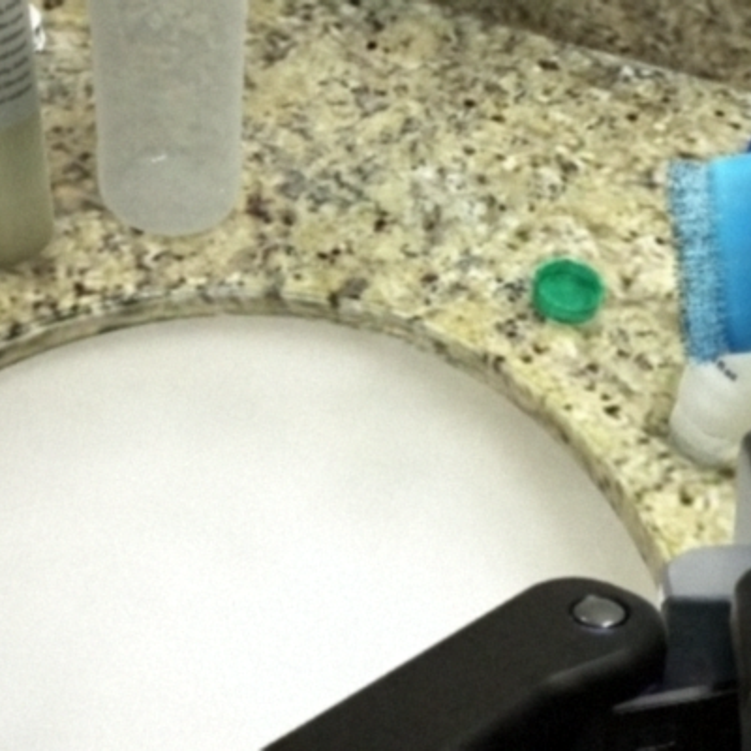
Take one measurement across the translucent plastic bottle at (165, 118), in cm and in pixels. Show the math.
True span ~ 5.7 cm
Edges: (95, 118), (241, 118)
Span in the image = 241 - 95 = 146 px
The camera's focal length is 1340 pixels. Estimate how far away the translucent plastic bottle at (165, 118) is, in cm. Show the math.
Distance = focal length * true span / span in the image = 1340 * 5.7 / 146 = 52.3 cm
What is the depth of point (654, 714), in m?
0.113
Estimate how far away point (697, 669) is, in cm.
11.7
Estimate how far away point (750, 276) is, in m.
0.150
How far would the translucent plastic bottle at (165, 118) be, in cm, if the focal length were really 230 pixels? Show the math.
Distance = focal length * true span / span in the image = 230 * 5.7 / 146 = 9.0 cm
